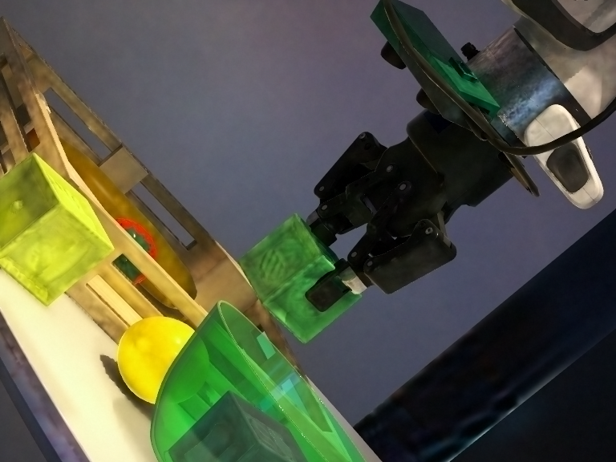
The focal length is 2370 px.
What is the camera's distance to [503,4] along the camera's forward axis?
2557 mm

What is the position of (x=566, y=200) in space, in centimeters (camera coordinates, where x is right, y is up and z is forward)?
(29.4, 3.5, 269.3)

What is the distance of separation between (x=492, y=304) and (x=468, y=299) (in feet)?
0.104

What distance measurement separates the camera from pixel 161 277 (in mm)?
1486

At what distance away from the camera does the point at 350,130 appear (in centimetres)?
257.5

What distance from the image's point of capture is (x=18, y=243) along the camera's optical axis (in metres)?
1.361

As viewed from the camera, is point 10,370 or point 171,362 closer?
point 10,370

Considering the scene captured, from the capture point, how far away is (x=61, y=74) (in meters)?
2.451

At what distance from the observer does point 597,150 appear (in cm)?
267.4

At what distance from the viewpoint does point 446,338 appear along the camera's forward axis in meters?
2.733

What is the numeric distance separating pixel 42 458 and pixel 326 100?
51.6 cm

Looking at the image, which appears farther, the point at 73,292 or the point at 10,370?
the point at 73,292

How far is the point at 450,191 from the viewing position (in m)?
1.607

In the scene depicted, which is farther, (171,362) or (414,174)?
(414,174)

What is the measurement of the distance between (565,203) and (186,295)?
1.255 metres

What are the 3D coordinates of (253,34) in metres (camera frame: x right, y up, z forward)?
(-0.057, 0.206, 2.492)

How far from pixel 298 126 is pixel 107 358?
1.133 metres
